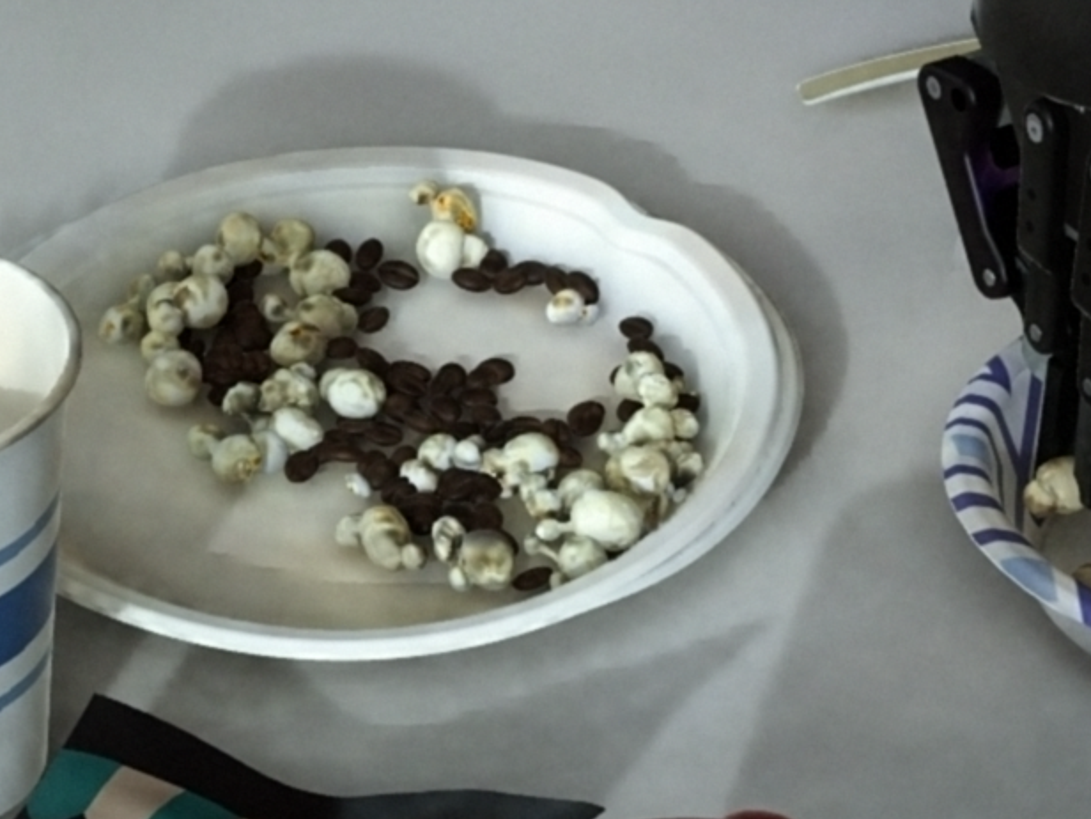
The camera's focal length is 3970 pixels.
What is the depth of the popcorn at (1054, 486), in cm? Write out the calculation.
Physical span ~ 1.3 cm
Opposite edges: (1023, 492), (1076, 482)
Span in the image = sqrt((1076 - 1023)**2 + (492 - 482)**2) = 54 px
Depth = focal length * physical span / span in the image = 3970 * 1.3 / 54 = 95.6 cm
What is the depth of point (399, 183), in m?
1.097
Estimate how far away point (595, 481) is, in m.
0.991
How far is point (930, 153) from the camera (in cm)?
113.7
